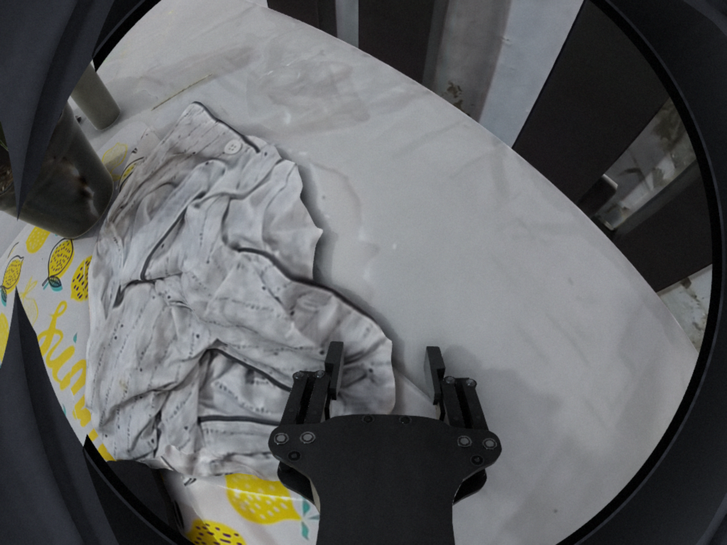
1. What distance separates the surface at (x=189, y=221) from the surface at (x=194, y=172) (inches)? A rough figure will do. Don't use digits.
two inches
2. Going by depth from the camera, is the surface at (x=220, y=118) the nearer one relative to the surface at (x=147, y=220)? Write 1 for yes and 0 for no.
0
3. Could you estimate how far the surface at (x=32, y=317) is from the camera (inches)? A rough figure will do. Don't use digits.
eight inches
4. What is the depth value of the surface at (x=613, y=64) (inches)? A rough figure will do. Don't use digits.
eight inches
